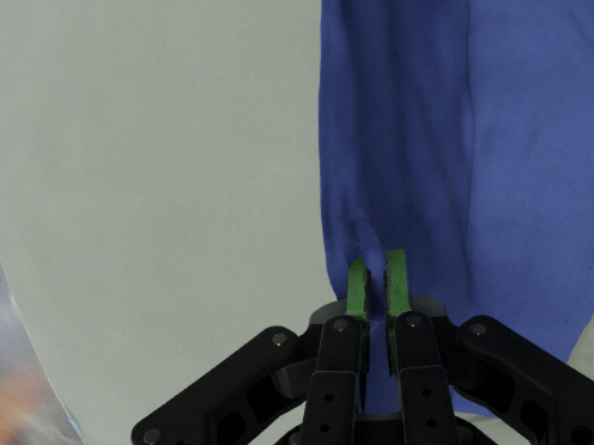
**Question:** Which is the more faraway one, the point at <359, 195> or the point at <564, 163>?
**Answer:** point at <564, 163>

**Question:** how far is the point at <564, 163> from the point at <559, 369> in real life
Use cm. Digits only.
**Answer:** 30.4

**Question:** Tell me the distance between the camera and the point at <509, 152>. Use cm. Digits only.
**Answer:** 32.1

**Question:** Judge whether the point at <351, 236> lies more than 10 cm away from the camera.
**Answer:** Yes

